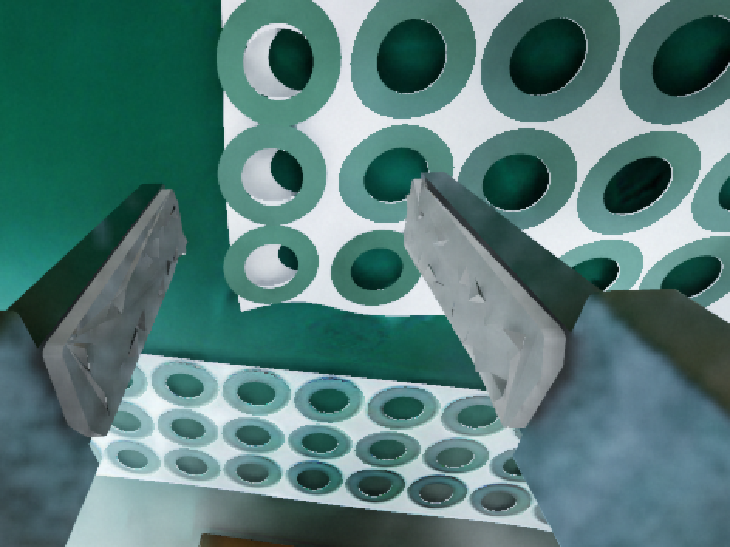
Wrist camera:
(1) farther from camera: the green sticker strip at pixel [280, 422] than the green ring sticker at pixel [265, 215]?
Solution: Yep.
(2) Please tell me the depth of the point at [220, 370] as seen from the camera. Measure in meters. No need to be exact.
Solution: Its depth is about 0.15 m.
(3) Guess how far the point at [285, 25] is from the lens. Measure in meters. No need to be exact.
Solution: Estimated at 0.07 m.
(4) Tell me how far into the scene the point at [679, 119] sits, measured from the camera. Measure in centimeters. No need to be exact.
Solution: Somewhere near 11 cm.
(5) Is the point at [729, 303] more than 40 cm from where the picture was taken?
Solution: Nope.
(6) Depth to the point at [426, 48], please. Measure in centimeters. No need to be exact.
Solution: The depth is 9 cm.
